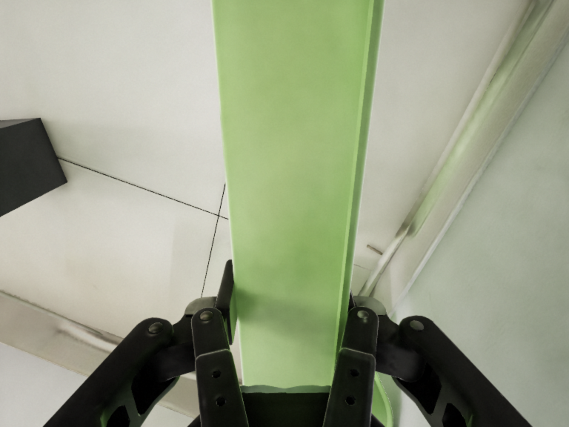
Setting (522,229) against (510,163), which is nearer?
(522,229)

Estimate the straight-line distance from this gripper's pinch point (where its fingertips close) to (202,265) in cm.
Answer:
48.3

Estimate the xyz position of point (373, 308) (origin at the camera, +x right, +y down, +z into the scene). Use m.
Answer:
(0.037, 0.039, 0.139)

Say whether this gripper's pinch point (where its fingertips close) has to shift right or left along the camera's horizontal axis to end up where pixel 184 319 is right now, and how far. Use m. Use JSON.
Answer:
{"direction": "left", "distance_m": 0.040}

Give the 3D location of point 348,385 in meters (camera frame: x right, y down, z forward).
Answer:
(0.018, 0.049, 0.096)

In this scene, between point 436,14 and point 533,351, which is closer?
point 533,351

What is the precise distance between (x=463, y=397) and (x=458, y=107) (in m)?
0.405

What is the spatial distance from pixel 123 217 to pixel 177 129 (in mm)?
216

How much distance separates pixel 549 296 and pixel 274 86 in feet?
0.743

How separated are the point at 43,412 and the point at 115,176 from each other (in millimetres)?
470

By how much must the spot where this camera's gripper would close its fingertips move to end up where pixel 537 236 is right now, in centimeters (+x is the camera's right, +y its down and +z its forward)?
(18.4, -1.4, 6.9)

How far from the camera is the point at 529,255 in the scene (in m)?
0.245

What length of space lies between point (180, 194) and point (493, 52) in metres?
0.477

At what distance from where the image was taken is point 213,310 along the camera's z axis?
0.426 feet

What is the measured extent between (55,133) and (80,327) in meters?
0.465

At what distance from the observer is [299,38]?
0.308 ft

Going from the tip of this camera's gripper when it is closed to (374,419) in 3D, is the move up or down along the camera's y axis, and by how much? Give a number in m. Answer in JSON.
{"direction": "down", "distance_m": 0.028}

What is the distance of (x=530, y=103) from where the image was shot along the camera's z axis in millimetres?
312

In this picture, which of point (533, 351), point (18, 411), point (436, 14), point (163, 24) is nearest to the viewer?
point (533, 351)

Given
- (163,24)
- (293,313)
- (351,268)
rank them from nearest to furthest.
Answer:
(351,268), (293,313), (163,24)

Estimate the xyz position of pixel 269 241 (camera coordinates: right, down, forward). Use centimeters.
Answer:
(-0.6, 1.1, 13.0)

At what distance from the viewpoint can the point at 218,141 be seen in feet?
1.653

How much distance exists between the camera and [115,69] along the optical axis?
0.482m

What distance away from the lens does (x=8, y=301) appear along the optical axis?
0.783 m

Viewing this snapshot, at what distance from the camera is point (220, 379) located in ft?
0.322

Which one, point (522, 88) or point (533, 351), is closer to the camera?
point (533, 351)

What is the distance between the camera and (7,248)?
0.717 meters
